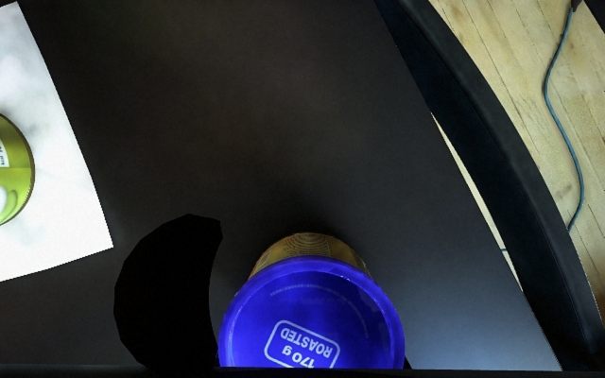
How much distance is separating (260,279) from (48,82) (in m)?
0.191

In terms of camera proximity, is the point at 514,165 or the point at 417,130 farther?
the point at 514,165

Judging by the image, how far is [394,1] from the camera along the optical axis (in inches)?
8.17

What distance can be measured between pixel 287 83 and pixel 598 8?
0.151 m

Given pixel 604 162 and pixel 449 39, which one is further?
pixel 604 162

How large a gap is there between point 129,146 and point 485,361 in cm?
28.3

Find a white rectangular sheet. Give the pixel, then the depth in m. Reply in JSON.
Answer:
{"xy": [66, 199], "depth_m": 0.198}

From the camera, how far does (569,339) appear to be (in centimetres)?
24.2

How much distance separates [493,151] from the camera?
221mm

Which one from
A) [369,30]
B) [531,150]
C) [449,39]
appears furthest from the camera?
[531,150]

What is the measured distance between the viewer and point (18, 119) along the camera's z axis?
0.636 feet

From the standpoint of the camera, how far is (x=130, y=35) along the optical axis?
0.189 metres

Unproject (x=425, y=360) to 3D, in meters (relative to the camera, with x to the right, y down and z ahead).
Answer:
(0.086, 0.119, 0.205)

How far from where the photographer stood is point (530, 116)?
2.987 ft

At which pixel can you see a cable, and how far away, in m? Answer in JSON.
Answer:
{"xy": [575, 4], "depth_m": 0.863}

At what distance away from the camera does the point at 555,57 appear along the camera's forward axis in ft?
2.901

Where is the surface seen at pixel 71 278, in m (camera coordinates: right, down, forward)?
(-0.160, 0.062, 0.204)

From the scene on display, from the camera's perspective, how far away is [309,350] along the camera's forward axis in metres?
0.140

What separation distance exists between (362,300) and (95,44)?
8.77 inches
